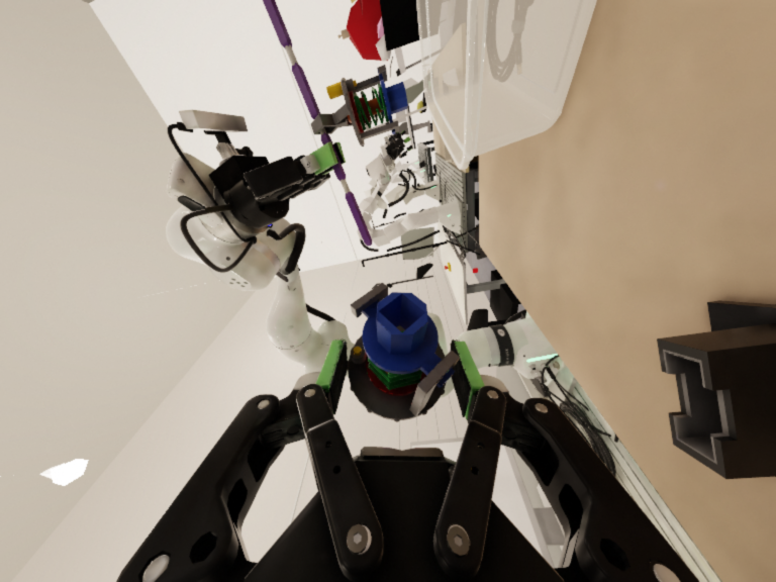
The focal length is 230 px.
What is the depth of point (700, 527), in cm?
20.2
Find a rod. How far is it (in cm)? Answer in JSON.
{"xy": [307, 94], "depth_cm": 26.2}
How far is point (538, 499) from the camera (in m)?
0.883
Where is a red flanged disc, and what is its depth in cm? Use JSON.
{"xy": [393, 392], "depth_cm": 13.6}
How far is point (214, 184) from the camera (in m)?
0.322
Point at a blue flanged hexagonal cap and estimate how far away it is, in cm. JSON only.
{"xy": [399, 351], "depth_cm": 11.0}
